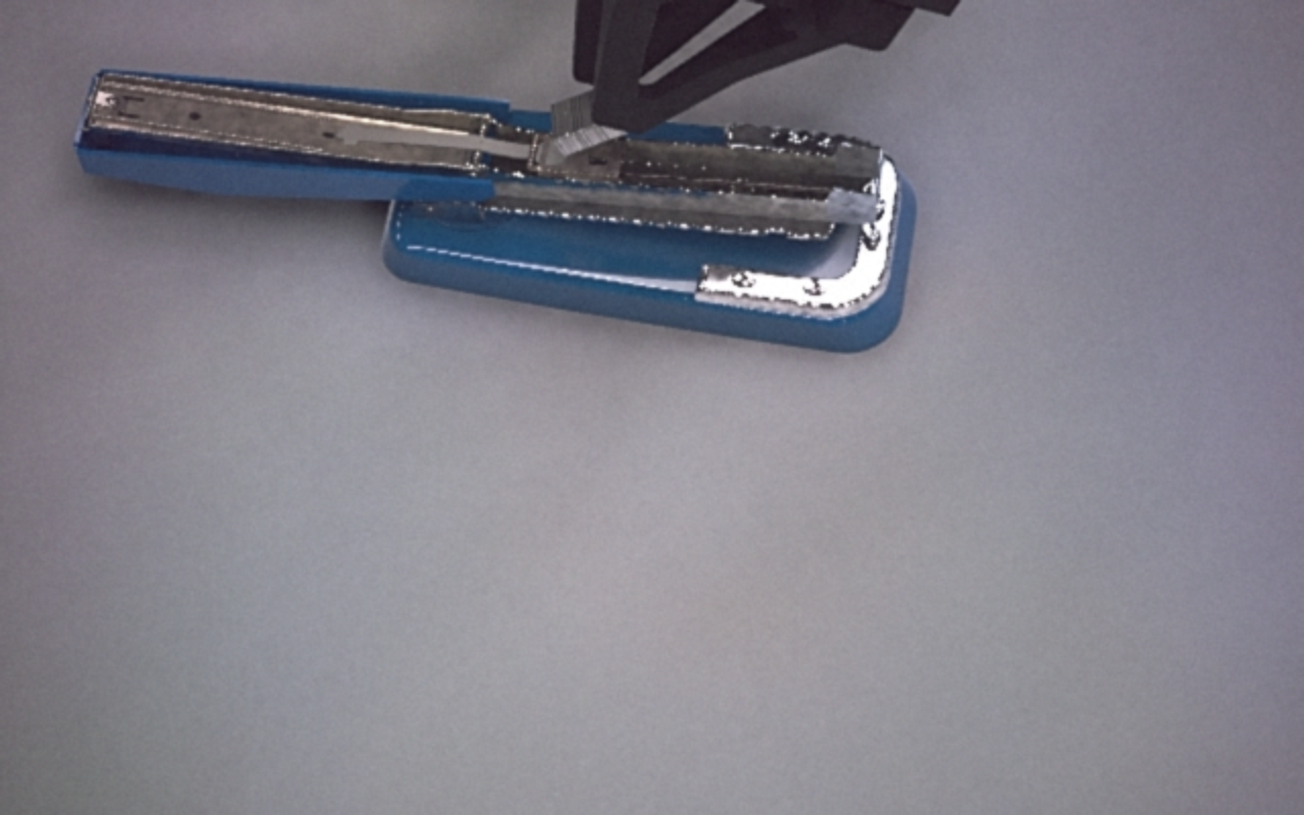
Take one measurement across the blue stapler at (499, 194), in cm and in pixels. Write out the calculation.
Physical size ≈ 21.9 cm
Endpoints: (75, 134), (910, 253)
Size in the image = √((910 - 75)² + (253 - 134)²) = 843 px
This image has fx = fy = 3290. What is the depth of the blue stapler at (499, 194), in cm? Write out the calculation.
Distance from the camera = focal length × physical size / size in the image = 3290 × 21.9 / 843 = 85.5 cm
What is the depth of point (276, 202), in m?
0.874
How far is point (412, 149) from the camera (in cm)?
85.0
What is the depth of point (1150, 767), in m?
0.788
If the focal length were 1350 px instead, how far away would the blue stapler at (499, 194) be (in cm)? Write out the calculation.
Distance from the camera = focal length × physical size / size in the image = 1350 × 21.9 / 843 = 35.1 cm
